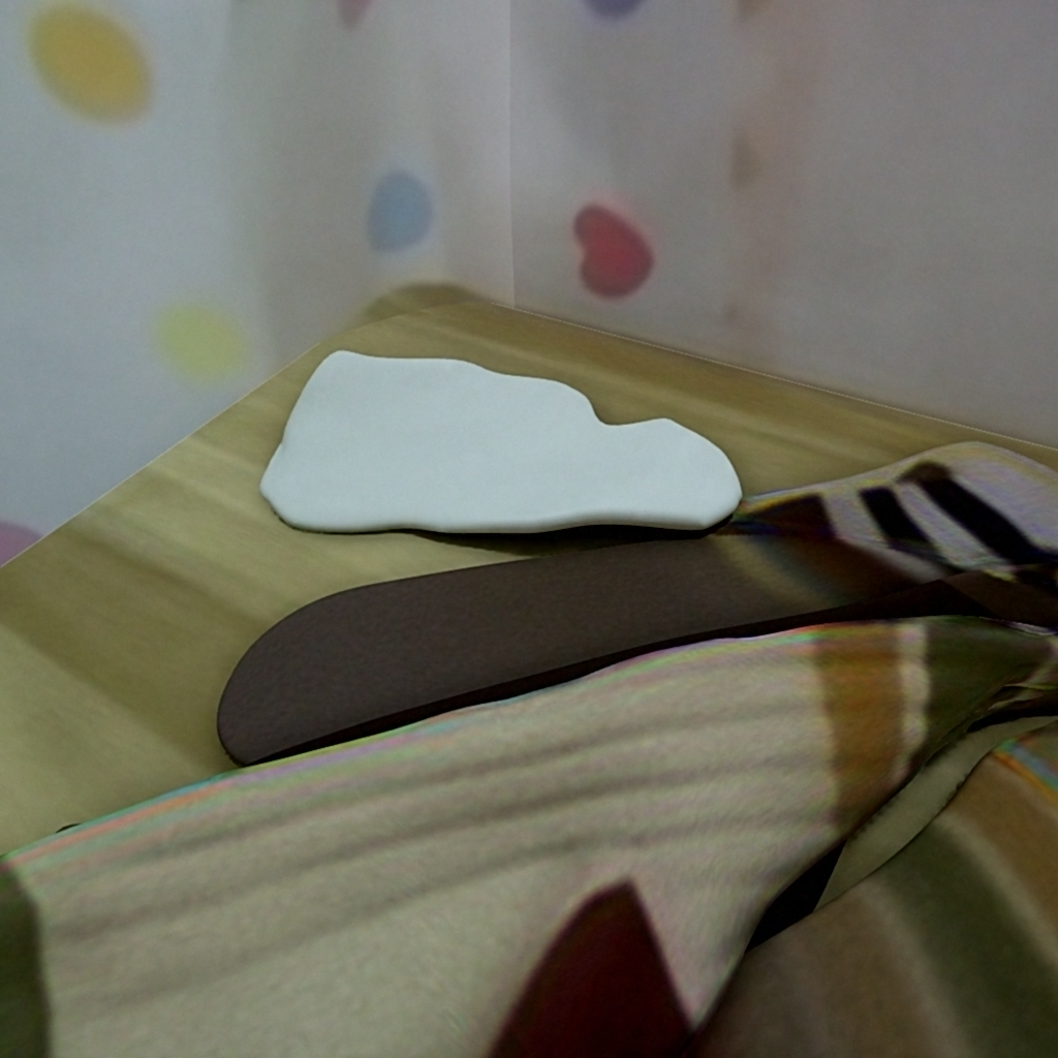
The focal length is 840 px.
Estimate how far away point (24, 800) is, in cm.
19.6
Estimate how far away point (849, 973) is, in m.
0.146
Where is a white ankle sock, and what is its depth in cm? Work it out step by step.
Location: (429, 416)
Edges: (282, 440), (713, 444)
Size in pixels = sqrt((713 - 282)^2 + (444 - 440)^2) = 431 px
Real size: about 14.1 cm
Depth = focal length * real size / size in pixels = 840 * 14.1 / 431 = 27.5 cm
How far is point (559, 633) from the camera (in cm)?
21.5
